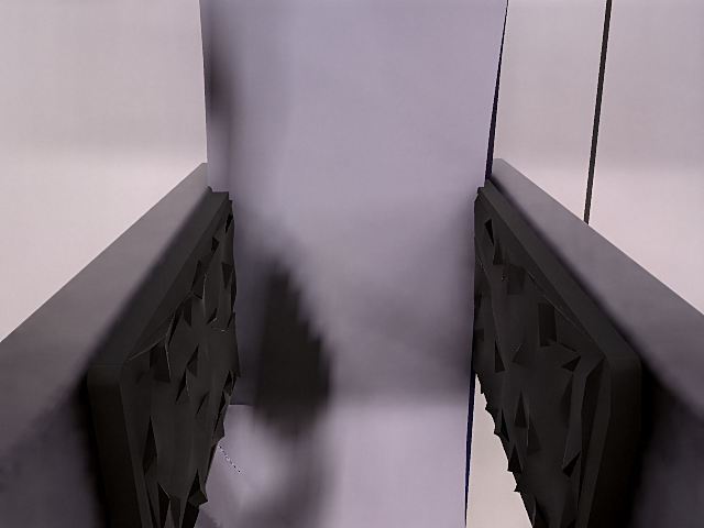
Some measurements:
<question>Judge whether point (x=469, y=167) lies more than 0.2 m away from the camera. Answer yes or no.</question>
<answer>No.</answer>
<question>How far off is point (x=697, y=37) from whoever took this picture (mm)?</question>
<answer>152 mm.</answer>
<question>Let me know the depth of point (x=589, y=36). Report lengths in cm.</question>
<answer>15.2 cm.</answer>
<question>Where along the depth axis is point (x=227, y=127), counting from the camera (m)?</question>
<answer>0.073 m.</answer>
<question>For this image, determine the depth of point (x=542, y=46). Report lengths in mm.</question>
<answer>153 mm.</answer>
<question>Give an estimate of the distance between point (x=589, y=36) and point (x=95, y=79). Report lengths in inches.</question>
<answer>4.9 in.</answer>
